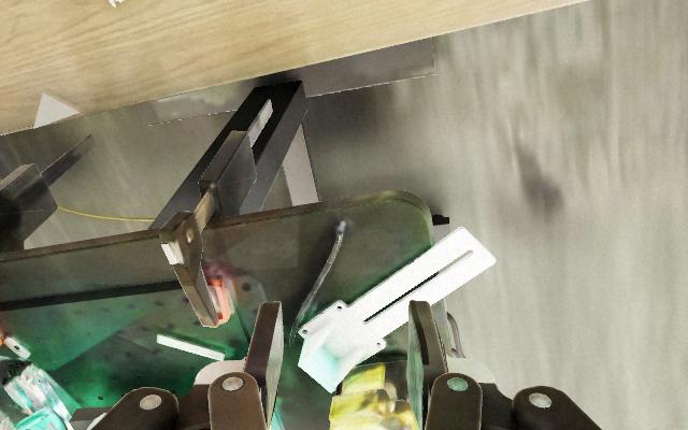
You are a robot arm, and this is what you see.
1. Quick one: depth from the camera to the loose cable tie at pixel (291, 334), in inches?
Roughly 20.0 in from the viewpoint.
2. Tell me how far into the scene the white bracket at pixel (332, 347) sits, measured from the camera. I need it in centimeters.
Approximately 50.9 cm.
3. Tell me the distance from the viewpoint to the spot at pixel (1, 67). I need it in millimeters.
639 mm or so.
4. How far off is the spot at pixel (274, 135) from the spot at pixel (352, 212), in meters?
0.508 m or so.
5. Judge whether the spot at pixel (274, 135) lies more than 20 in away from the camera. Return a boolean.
True
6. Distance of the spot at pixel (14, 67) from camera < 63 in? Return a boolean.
True
